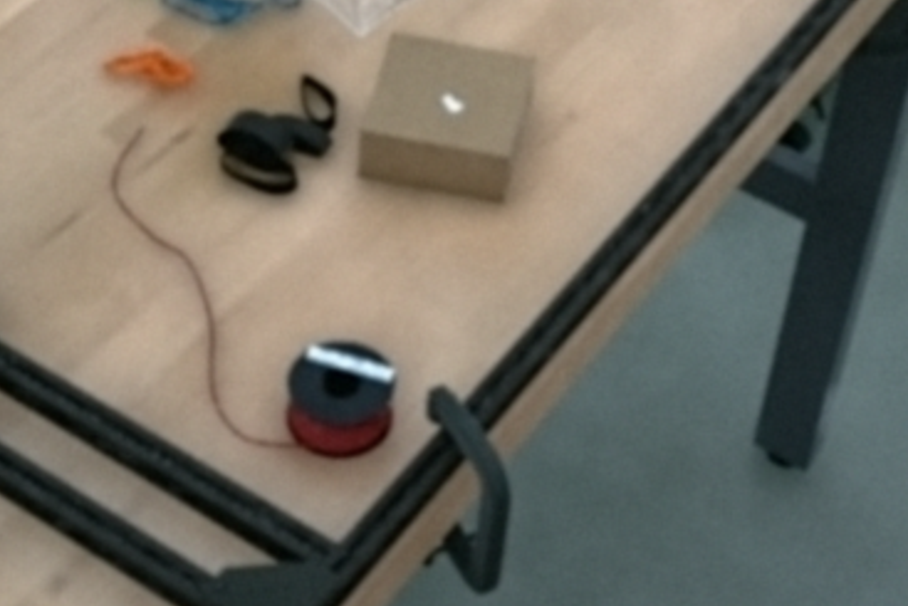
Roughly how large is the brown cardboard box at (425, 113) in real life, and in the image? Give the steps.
Real span ≈ 10.8 cm
Edge pixels: (368, 103), (524, 132)
Span in pixels = √((524 − 368)² + (132 − 103)²) = 159 px
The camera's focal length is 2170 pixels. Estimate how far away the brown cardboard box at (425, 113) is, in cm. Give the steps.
Distance from the camera = focal length × real span / span in pixels = 2170 × 10.8 / 159 = 147.4 cm
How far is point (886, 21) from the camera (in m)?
2.049
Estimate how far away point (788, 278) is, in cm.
268.8
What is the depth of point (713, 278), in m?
2.676
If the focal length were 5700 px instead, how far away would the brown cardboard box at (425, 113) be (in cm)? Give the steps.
Distance from the camera = focal length × real span / span in pixels = 5700 × 10.8 / 159 = 387.2 cm
